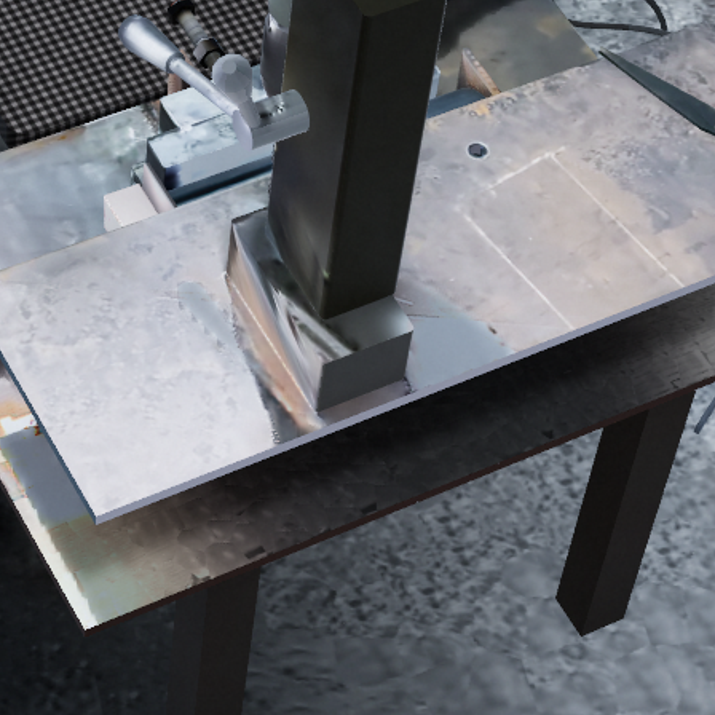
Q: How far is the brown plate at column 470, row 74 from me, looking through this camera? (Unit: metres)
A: Estimated at 2.64 meters.
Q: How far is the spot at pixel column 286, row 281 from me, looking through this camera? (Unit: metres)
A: Estimated at 2.35 meters.
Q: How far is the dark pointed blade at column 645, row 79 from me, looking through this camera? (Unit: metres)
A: Estimated at 2.61 meters.
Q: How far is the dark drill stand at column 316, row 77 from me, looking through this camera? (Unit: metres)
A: Estimated at 2.17 meters.
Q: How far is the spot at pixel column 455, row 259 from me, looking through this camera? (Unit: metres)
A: Estimated at 2.47 meters.
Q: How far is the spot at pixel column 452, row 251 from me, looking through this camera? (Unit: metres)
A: Estimated at 2.47 meters.
